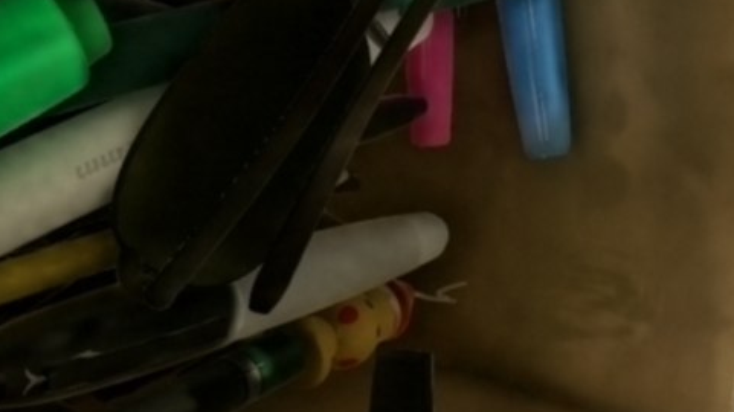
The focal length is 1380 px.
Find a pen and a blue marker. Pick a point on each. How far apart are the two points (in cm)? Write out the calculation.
Pen: pixel (193, 394), depth ≈ 25.5 cm
Blue marker: pixel (537, 96), depth ≈ 28.2 cm
Offset across the image ≈ 9.0 cm
Depth offset = 28.2 − 25.5 = 2.7 cm
Straight-line distance = √(offset across the image² + depth offset²) = √(9.0² + 2.7²) = 9.4 cm
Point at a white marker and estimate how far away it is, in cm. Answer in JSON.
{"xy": [48, 188], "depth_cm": 20.3}
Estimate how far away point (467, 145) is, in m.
0.312
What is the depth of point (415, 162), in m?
0.322
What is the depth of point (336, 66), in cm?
21.5
